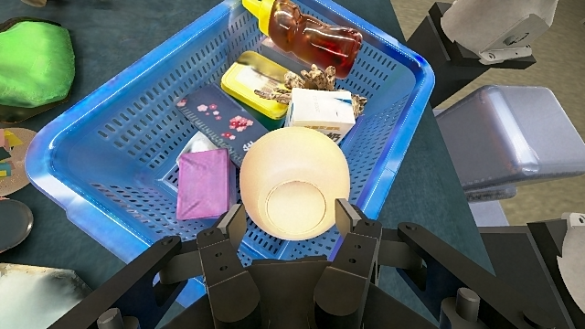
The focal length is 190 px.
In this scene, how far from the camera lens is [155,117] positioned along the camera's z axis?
211 mm

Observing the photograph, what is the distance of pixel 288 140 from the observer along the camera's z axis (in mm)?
167

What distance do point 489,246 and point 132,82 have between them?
596mm

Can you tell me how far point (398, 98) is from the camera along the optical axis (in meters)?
0.27

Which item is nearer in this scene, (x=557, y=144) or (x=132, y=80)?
(x=132, y=80)

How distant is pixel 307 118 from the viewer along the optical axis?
0.18 m

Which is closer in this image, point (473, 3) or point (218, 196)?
point (218, 196)

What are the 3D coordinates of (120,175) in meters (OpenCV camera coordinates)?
(-0.178, 0.011, 0.200)

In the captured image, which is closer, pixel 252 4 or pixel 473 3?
pixel 252 4

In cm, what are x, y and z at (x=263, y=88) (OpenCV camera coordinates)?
(-3.7, -9.9, 25.1)

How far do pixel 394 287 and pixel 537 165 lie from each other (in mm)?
348

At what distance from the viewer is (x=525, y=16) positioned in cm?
34.5

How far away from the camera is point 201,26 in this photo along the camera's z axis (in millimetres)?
210

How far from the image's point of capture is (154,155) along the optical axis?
231 mm

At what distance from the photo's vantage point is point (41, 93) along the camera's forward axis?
235mm

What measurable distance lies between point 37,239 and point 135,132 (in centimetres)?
16.5

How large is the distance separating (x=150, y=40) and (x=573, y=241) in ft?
2.37
